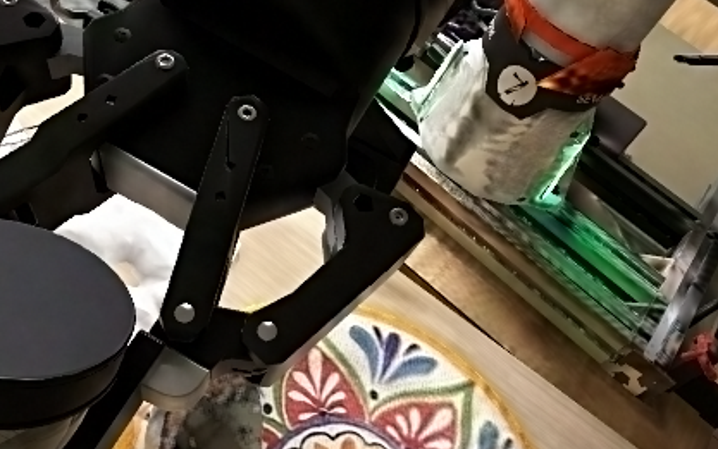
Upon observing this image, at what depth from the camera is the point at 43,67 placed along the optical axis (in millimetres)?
184

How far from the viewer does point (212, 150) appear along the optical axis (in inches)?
6.58

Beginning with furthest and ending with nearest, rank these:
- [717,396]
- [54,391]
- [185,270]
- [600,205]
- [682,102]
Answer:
[682,102]
[600,205]
[717,396]
[185,270]
[54,391]

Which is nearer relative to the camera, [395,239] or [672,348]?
[395,239]

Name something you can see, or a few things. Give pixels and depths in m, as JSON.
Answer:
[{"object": "ladle", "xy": [224, 446], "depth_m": 0.360}]

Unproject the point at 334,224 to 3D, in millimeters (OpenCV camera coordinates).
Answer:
(-7, 0, 181)

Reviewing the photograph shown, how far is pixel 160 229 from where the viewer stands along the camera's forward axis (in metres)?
0.436

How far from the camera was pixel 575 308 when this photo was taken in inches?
23.65

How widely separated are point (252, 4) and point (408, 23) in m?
0.055

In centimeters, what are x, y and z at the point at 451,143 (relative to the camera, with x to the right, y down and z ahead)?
(8.4, -7.4, 62.1)

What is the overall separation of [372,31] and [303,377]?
27.2 centimetres

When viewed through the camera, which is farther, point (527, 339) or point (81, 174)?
point (527, 339)

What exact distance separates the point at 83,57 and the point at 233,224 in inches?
2.70

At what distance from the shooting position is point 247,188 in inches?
6.51

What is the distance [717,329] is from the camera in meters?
0.691

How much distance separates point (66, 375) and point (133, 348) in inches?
1.24

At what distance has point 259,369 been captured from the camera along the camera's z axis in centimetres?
16.6

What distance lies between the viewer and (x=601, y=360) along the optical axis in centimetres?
61.0
